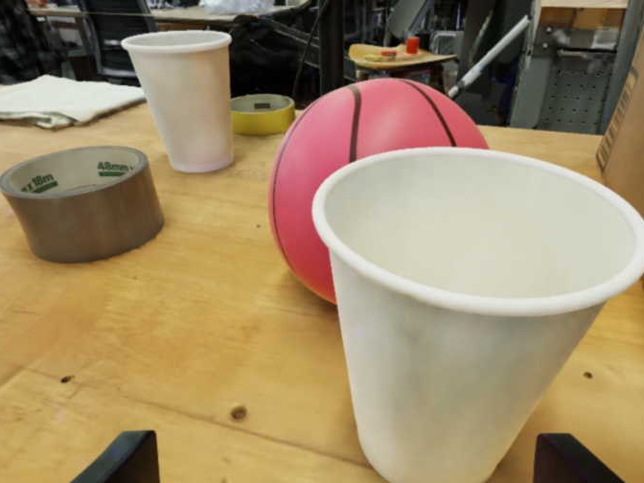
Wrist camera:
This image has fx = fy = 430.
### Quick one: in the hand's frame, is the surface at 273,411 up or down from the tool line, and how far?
You'd move 3.3 cm down.

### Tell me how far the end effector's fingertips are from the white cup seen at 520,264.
It's 9.3 cm.

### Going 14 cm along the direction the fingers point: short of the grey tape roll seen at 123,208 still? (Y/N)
Y

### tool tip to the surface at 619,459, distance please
Something like 13.2 cm.

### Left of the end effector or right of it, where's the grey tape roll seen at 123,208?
Left, that's it.

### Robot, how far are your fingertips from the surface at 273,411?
That's about 9.2 cm.

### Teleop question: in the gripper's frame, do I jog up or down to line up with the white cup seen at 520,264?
Go up.

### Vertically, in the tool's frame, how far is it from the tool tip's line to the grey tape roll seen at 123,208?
Just 5.6 cm up.

